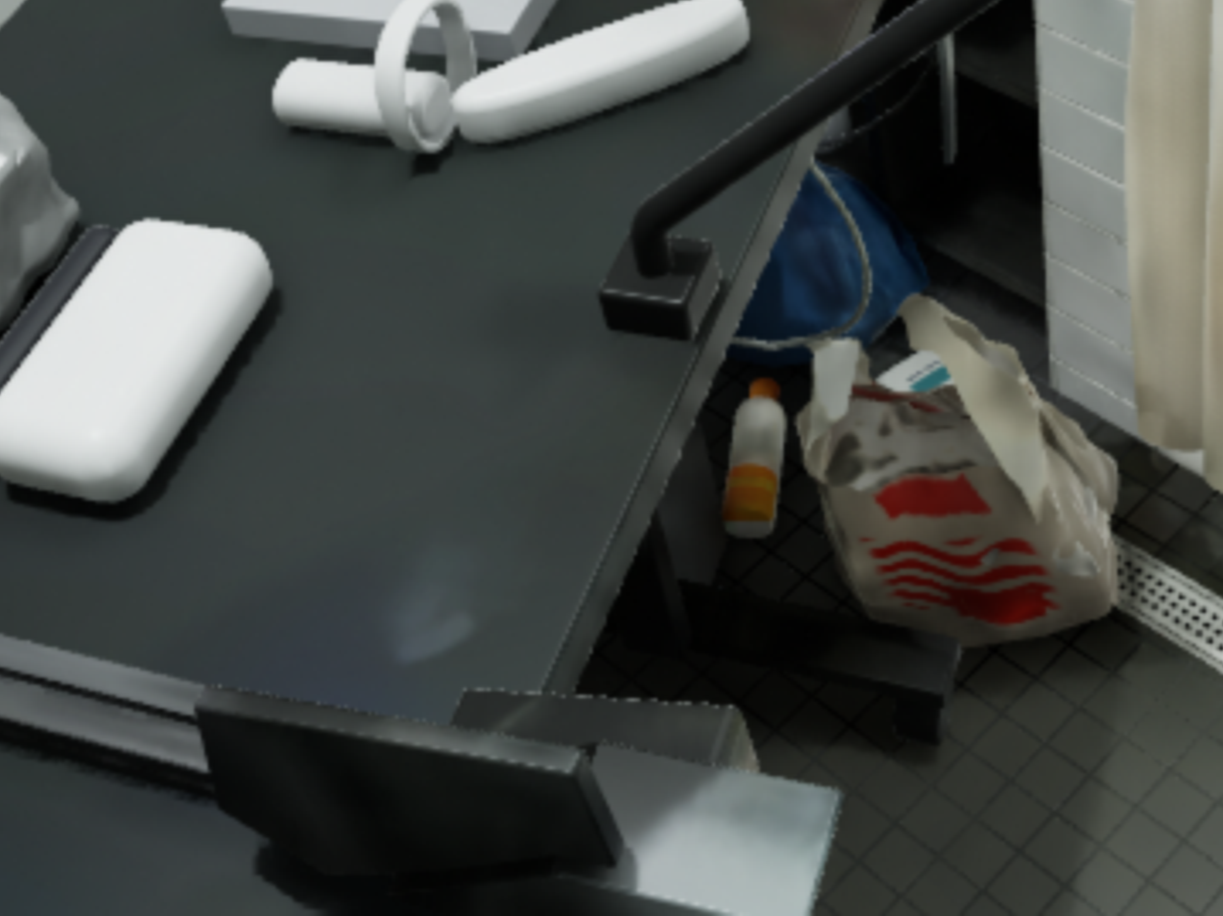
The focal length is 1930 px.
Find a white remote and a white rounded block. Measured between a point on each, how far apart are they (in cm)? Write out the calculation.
White remote: pixel (533, 93), depth ≈ 112.3 cm
White rounded block: pixel (110, 369), depth ≈ 99.2 cm
Difference in the image plane ≈ 26.2 cm
Depth difference = 112.3 - 99.2 = 13.1 cm
Distance = √(difference in the image plane² + depth difference²) = √(26.2² + 13.1²) = 29.3 cm
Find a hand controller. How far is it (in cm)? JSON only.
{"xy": [430, 117], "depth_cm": 114.7}
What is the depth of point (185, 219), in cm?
114.9
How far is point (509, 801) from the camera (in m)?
0.71
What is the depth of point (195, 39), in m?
1.28
